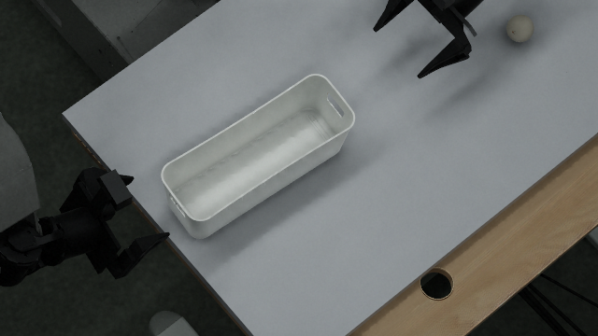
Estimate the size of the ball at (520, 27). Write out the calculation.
Actual size: about 3.9 cm
Opposite edges: (520, 14), (520, 42)
Size in pixels = 42 - 14 = 28 px
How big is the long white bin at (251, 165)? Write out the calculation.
Actual size: about 28.3 cm
Opposite edges: (172, 210), (344, 98)
Size in pixels = sqrt((344 - 172)^2 + (210 - 98)^2) = 205 px
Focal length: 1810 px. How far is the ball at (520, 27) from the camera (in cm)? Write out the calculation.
Depth = focal length * actual size / size in pixels = 1810 * 3.9 / 28 = 252.1 cm
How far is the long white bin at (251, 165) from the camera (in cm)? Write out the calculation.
Depth = focal length * actual size / size in pixels = 1810 * 28.3 / 205 = 249.9 cm
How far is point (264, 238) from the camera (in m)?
2.49
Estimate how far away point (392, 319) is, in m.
2.48
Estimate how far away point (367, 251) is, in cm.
249.5
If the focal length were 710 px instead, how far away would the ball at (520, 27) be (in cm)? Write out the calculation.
Depth = focal length * actual size / size in pixels = 710 * 3.9 / 28 = 98.9 cm
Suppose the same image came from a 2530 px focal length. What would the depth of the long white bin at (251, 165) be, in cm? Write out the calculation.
Depth = focal length * actual size / size in pixels = 2530 * 28.3 / 205 = 349.3 cm
